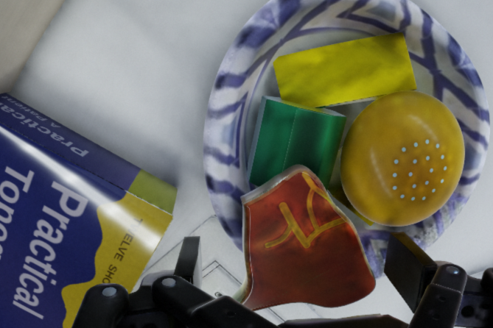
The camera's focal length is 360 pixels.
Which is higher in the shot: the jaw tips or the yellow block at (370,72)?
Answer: The yellow block at (370,72) is higher in the shot.
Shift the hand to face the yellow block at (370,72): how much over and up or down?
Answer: Approximately 35 mm to the right and 81 mm up.
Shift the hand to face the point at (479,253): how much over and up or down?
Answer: Approximately 160 mm to the right and 37 mm down.
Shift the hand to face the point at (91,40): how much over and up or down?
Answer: Approximately 102 mm to the left and 99 mm up.
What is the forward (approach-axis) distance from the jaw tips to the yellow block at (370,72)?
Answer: Approximately 7 mm.
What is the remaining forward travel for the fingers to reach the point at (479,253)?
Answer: The point at (479,253) is 49 mm ahead.
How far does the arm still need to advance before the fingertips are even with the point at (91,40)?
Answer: Roughly 29 mm.
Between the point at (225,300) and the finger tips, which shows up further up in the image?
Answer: The finger tips are further up in the image.
